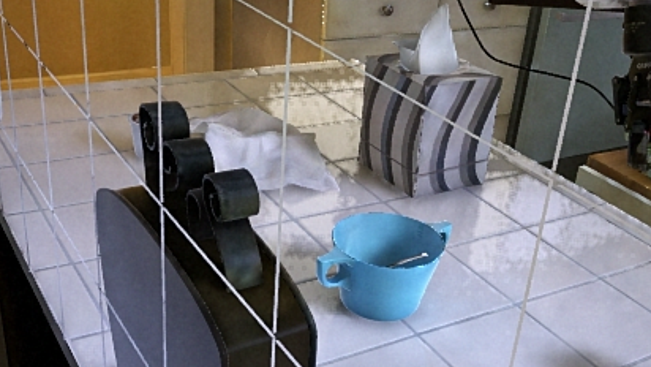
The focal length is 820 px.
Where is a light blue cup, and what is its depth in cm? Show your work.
Position in the image: (395, 233)
Edges: (331, 235), (429, 281)
Size in the image = √((429 - 331)² + (281 - 235)²) = 108 px
True size ≈ 9.2 cm
Distance from the camera = focal length · true size / size in the image = 820 · 9.2 / 108 = 69.9 cm
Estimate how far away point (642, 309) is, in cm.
76.4
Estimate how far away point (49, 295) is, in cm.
68.5
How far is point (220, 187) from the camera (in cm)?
37.0
